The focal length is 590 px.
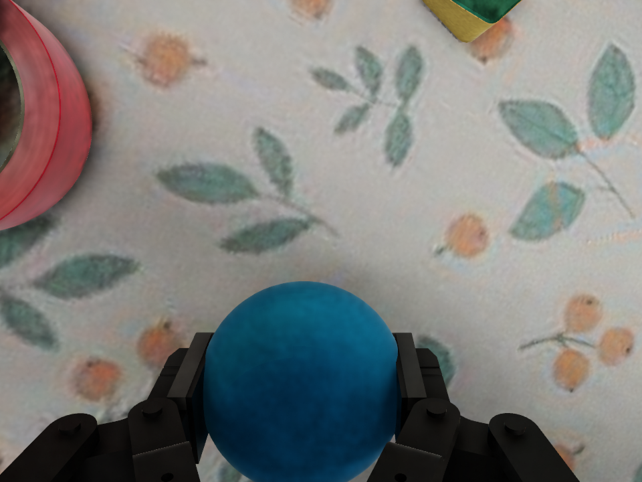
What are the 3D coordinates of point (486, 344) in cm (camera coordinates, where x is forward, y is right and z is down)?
(29.8, 8.4, 5.3)

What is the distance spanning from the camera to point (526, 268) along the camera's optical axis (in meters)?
0.297

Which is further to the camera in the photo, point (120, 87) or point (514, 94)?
point (514, 94)

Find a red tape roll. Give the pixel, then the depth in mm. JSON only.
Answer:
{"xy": [54, 88], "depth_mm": 217}

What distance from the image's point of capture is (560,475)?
0.126m

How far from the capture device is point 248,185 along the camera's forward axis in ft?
0.896

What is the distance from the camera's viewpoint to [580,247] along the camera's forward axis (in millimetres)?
299

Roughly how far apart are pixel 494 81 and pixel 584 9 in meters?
0.058

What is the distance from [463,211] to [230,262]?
11.5cm

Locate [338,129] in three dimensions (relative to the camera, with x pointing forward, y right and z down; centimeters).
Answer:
(27.6, 0.8, -5.2)

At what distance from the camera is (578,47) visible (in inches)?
11.31

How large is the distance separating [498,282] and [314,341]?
0.543 ft

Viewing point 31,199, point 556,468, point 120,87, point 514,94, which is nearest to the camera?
point 556,468

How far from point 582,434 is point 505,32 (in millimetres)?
211

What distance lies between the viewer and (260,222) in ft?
0.905

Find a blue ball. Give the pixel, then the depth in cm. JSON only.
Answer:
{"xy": [328, 421], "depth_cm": 15.3}

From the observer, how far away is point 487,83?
11.15 inches

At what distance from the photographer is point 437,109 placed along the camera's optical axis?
28.1cm

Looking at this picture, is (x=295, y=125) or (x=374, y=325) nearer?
(x=374, y=325)
